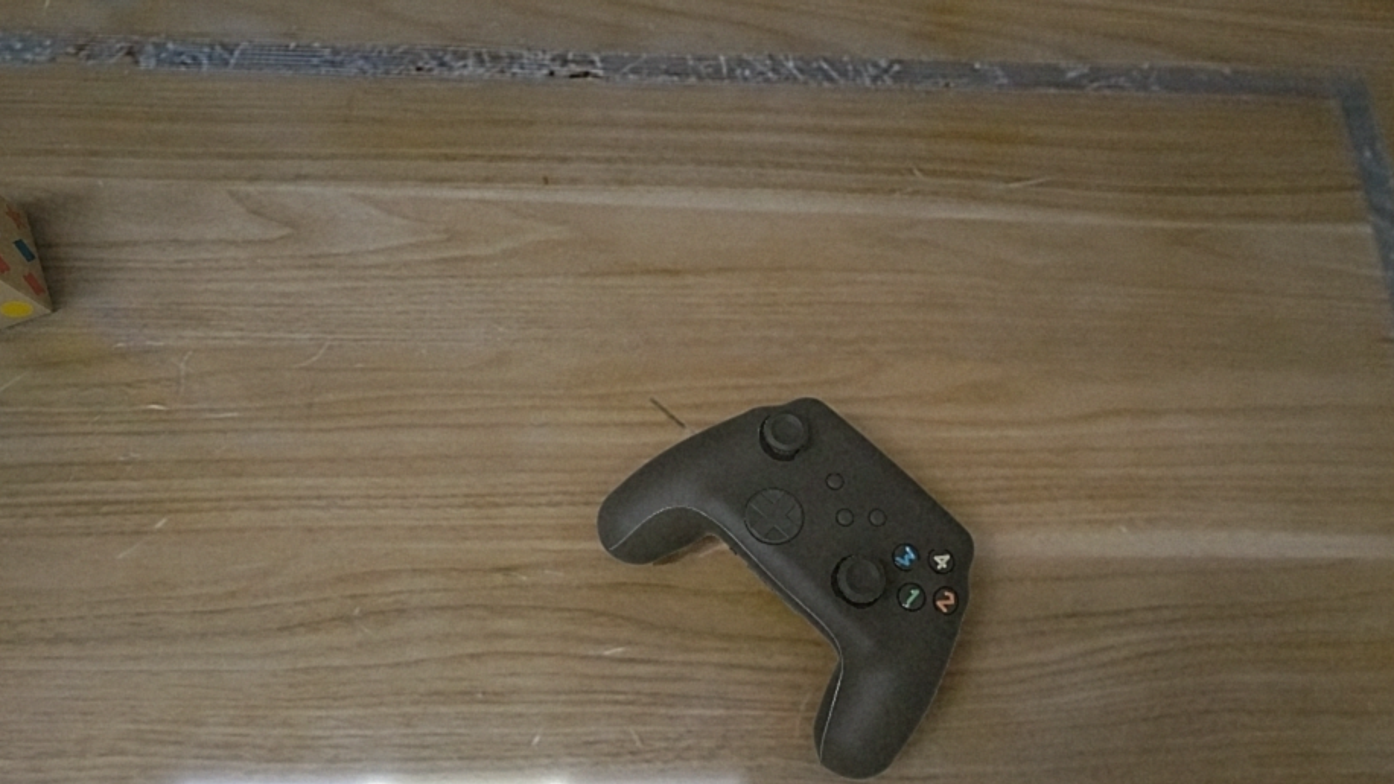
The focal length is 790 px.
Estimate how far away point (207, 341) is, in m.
0.36
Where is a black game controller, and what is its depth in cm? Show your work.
Location: (892, 603)
Opposite edges: (684, 438), (937, 690)
Apparent size = sqrt((937 - 684)^2 + (690 - 438)^2) = 357 px
Physical size ≈ 13.9 cm
Distance = focal length * physical size / apparent size = 790 * 13.9 / 357 = 30.8 cm
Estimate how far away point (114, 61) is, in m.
0.40
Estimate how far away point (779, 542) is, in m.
0.30
